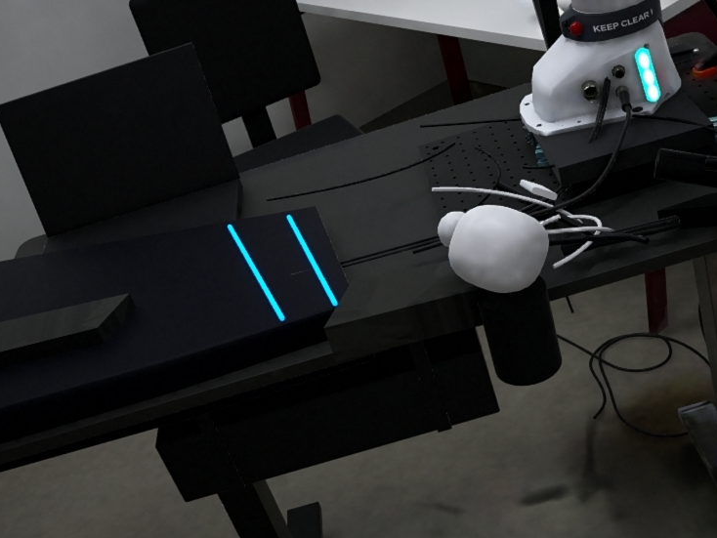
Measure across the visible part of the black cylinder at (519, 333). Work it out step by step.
Physical span ≈ 7.9 cm
Opposite edges: (487, 342), (554, 325)
Span in pixels = √((554 - 487)² + (342 - 325)²) = 69 px
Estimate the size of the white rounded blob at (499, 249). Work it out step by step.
Physical span ≈ 12.6 cm
Opposite edges: (437, 228), (543, 264)
Span in pixels = √((543 - 437)² + (264 - 228)²) = 112 px
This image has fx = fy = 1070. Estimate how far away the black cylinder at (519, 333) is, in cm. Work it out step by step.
Depth = focal length · physical span / span in pixels = 1070 · 7.9 / 69 = 122.5 cm
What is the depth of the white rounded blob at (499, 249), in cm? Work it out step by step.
Depth = focal length · physical span / span in pixels = 1070 · 12.6 / 112 = 120.4 cm
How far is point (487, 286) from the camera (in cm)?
113.3
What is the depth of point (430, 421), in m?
1.458
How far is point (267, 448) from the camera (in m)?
1.457
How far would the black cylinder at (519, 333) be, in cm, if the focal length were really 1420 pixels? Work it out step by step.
Depth = focal length · physical span / span in pixels = 1420 · 7.9 / 69 = 162.6 cm
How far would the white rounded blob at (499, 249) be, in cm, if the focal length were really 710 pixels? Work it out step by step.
Depth = focal length · physical span / span in pixels = 710 · 12.6 / 112 = 79.9 cm
